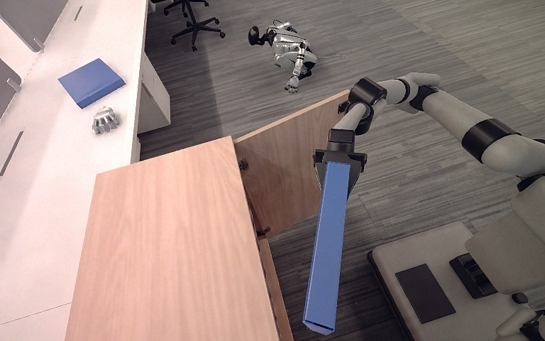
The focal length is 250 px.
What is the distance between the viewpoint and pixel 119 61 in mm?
1395

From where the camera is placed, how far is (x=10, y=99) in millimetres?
1279

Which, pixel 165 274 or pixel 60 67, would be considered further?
pixel 60 67

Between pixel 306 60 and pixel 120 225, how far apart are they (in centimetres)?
197.9

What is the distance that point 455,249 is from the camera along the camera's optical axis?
3.713 feet

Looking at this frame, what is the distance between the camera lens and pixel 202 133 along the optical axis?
2060 mm

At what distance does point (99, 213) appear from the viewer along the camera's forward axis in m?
0.654

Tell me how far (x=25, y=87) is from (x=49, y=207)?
958 millimetres

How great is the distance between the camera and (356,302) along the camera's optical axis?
1.233 metres

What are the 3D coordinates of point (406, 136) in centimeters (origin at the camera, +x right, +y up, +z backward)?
(95.6, 24.0, -176.7)

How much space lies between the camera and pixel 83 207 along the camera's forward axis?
2.784 ft

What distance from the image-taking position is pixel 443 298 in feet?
3.365

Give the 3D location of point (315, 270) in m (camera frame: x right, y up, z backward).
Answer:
(0.055, -0.128, -0.319)

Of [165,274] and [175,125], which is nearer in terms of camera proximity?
[165,274]

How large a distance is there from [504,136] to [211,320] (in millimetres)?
698

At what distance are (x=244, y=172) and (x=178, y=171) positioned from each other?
253mm

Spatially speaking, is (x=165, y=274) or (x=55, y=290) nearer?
(x=165, y=274)
